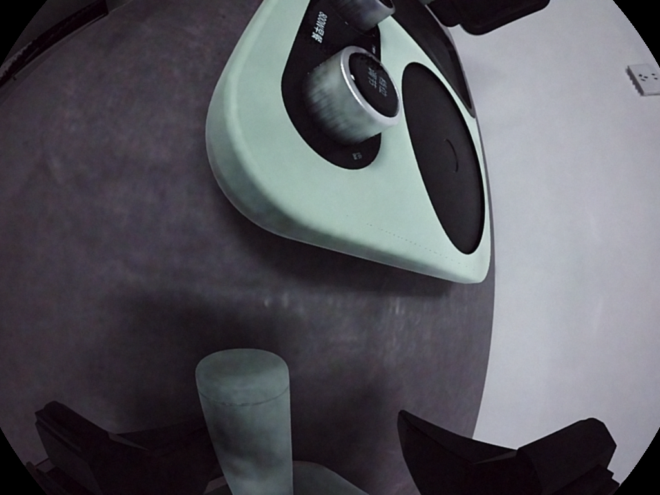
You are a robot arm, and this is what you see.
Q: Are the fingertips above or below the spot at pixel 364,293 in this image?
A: The fingertips appear below the spot at pixel 364,293 in the image.
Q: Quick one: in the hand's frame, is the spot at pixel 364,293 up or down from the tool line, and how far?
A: Go 5.8 cm up.
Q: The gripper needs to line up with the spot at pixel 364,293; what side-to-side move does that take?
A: That's 3.1 cm to the right.
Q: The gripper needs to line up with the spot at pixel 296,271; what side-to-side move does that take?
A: That's 1.0 cm to the left.
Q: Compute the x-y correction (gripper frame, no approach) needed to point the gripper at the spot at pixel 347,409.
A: Move 2.0 cm to the right and 2.6 cm down.
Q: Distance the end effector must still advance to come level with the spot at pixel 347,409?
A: It's 6.3 cm.
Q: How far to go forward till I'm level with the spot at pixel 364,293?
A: Looks like 7.2 cm.
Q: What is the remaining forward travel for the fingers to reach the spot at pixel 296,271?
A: The spot at pixel 296,271: 3.5 cm.
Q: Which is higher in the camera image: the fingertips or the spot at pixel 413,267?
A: In the camera image, the spot at pixel 413,267 appears higher than the fingertips.
